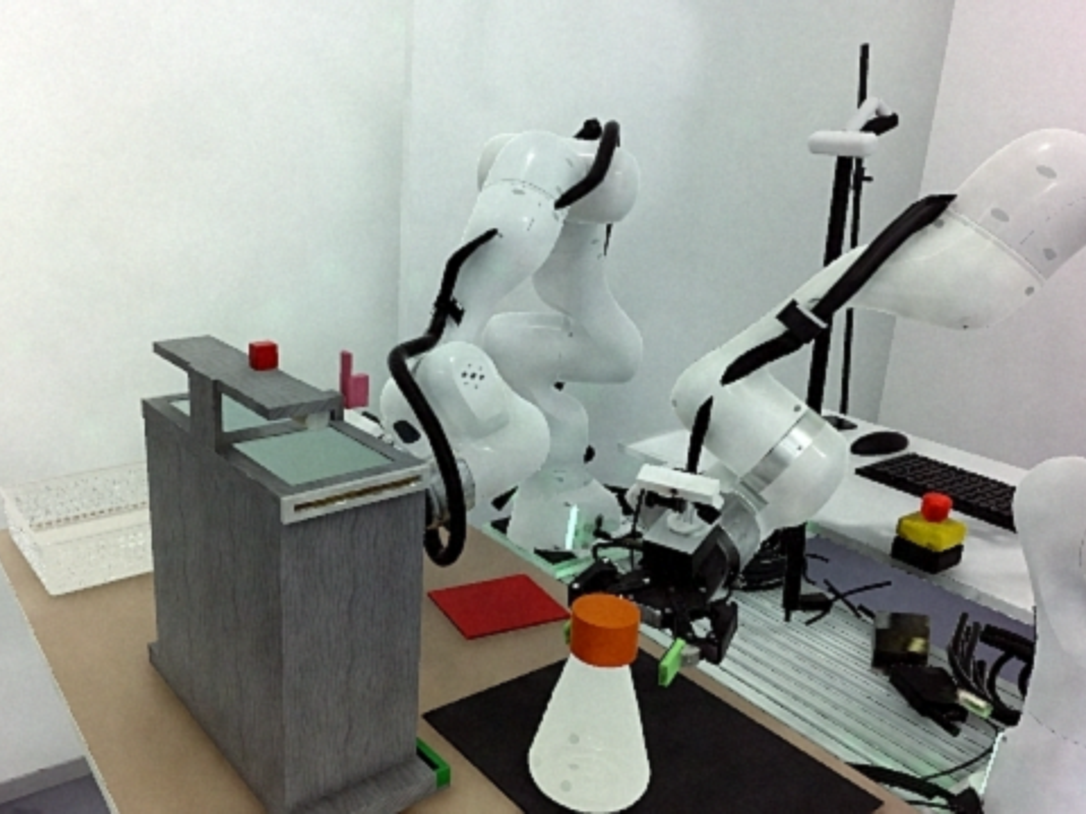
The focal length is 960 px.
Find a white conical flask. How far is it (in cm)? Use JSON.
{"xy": [598, 742], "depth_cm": 79.9}
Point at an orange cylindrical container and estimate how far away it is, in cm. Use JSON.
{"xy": [596, 618], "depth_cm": 79.2}
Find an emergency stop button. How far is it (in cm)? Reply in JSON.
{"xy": [937, 546], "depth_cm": 141.5}
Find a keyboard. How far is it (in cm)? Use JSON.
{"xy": [908, 478], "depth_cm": 175.7}
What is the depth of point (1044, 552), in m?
0.946
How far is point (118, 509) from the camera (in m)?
1.389
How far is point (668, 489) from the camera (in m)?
0.870
